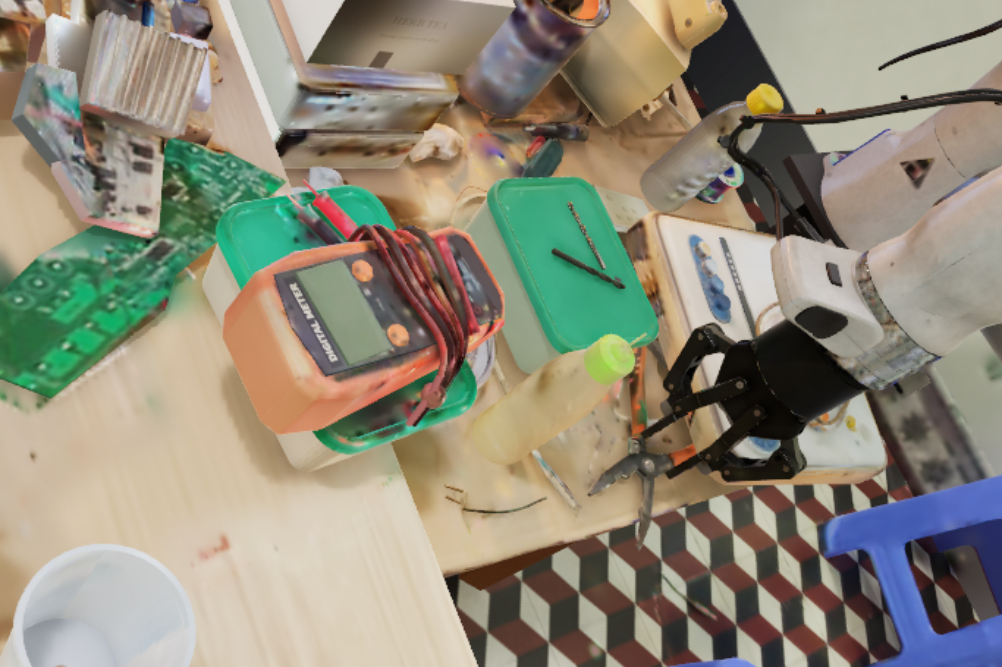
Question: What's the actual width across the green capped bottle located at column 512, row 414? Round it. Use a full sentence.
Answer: A gripper closing on the green capped bottle located at column 512, row 414 needs an opening of about 0.05 m.

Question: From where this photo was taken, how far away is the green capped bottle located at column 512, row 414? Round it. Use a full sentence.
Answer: As far as I can tell, the green capped bottle located at column 512, row 414 is 0.79 m from the camera.

